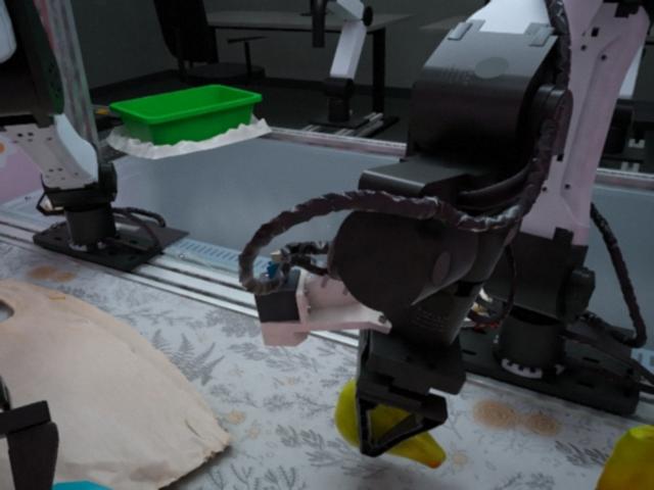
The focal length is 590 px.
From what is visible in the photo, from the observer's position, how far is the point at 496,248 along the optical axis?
0.36 metres

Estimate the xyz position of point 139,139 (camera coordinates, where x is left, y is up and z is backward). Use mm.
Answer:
(413, 233, -1308)

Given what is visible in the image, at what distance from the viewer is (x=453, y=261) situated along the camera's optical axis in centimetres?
30.9

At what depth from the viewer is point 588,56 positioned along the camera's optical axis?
0.48m

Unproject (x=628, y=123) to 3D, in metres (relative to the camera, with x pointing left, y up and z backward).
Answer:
(-0.573, 0.232, -1.126)

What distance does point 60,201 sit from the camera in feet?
2.57

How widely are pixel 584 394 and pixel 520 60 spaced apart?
0.34 meters

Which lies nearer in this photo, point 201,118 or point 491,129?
point 491,129

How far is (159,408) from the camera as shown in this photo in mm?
524

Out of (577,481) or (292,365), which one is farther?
(292,365)

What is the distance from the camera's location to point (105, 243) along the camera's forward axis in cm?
83.3

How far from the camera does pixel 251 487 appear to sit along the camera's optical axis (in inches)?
18.51

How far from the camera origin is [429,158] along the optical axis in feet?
1.15

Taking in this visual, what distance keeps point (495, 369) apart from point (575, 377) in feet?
0.24

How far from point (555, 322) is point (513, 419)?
0.10m

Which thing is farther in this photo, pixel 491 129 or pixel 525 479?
pixel 525 479

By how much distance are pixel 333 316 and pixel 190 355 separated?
0.911 feet

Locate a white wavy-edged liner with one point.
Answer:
[120, 138]
